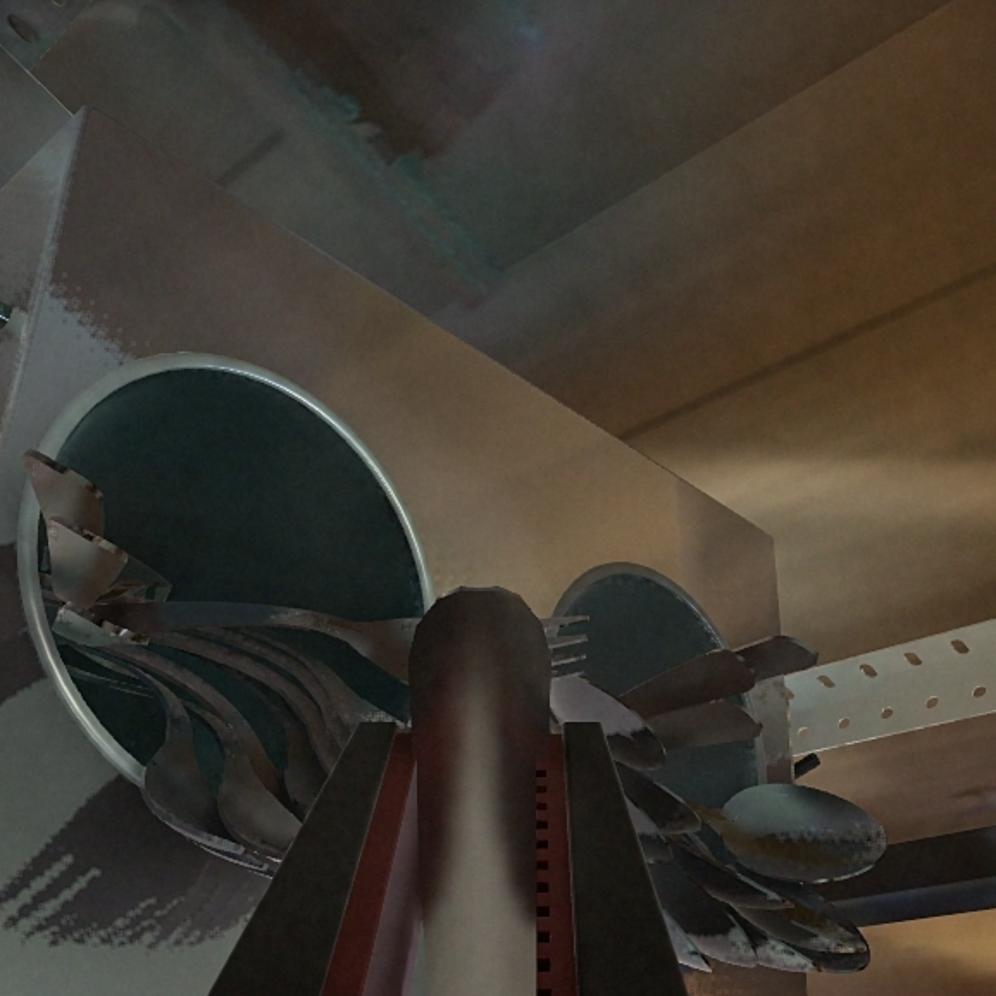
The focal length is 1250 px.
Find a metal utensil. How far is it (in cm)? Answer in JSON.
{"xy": [724, 717], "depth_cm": 34.9}
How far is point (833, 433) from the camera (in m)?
0.554
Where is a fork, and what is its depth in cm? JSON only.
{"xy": [262, 821], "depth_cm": 27.1}
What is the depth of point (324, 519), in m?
0.358
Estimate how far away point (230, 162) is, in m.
0.527
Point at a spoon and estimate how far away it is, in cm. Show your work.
Location: (788, 831)
Opposite edges: (713, 833), (883, 833)
Size in pixels = 883 - 713 = 170 px
Real size ~ 5.8 cm
Depth = focal length * real size / size in pixels = 1250 * 5.8 / 170 = 42.6 cm
